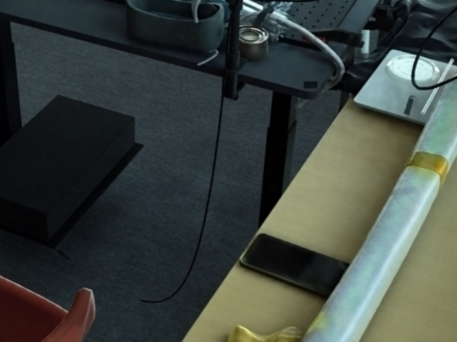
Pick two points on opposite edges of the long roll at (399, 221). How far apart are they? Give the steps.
True size ≈ 6.4 cm
Endpoints: (380, 211), (418, 232)
Apparent size = √((418 − 380)² + (232 − 211)²) = 43 px
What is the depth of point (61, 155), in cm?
239.7
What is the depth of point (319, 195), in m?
1.45
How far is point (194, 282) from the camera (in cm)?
229.0
